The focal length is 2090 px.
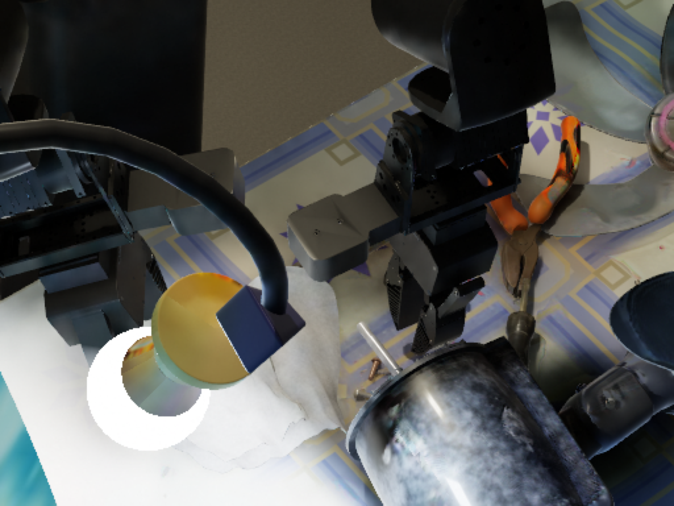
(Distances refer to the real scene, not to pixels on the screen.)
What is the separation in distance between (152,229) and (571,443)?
16.70 inches

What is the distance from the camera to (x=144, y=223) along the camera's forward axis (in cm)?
136.9

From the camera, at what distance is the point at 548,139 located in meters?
1.850

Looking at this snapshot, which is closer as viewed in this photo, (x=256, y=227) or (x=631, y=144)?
(x=256, y=227)

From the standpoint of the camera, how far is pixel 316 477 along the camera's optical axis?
63.47 inches

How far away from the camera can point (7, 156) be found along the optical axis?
49.69 inches

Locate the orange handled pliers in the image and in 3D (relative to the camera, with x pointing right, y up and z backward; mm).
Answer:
(564, 179), at (193, 62, -1783)

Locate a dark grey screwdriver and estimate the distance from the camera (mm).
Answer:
(521, 331), 1688 mm

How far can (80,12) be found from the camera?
1754mm

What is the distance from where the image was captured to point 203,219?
135.9cm

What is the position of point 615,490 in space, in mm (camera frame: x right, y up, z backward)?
(216, -185, -1626)

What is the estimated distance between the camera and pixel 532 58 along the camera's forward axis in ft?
4.604

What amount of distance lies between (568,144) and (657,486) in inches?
13.02

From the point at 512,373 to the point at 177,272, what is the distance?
0.319 meters

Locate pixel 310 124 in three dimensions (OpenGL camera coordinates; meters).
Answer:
(-0.036, 0.171, -2.788)

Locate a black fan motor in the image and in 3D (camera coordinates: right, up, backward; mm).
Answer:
(474, 442), at (98, -135, -1492)

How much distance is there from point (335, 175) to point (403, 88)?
12.3 cm

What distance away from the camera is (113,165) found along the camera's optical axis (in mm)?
1365

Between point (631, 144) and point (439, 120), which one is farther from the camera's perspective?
point (631, 144)
